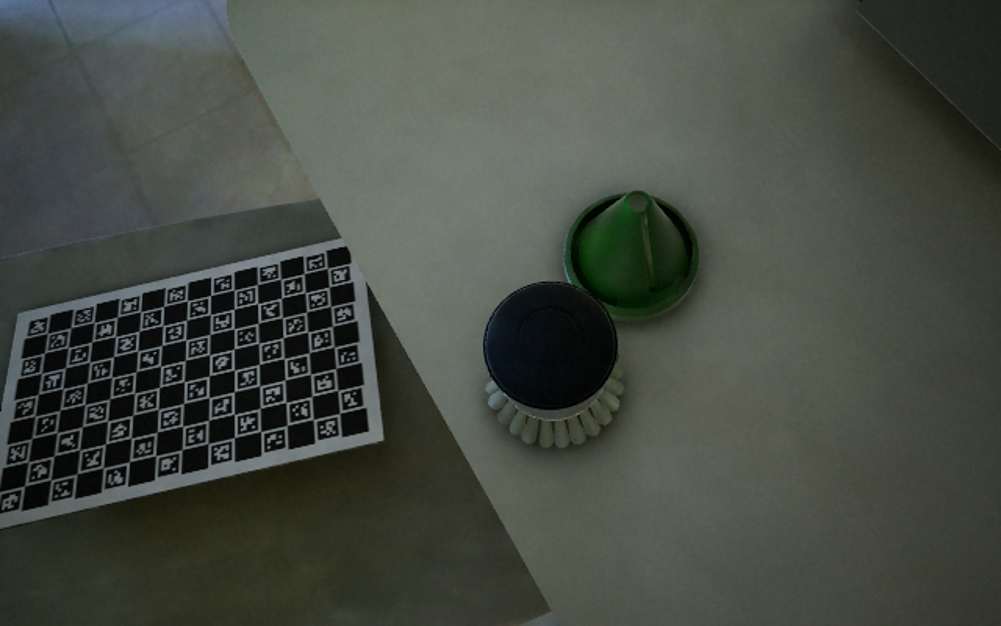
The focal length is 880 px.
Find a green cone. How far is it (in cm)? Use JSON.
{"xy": [620, 259], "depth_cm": 42.7}
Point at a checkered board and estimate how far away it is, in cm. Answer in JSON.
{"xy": [80, 445], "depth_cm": 66.9}
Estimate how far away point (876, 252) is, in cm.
45.7
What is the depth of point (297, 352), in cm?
69.0
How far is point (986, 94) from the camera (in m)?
0.428
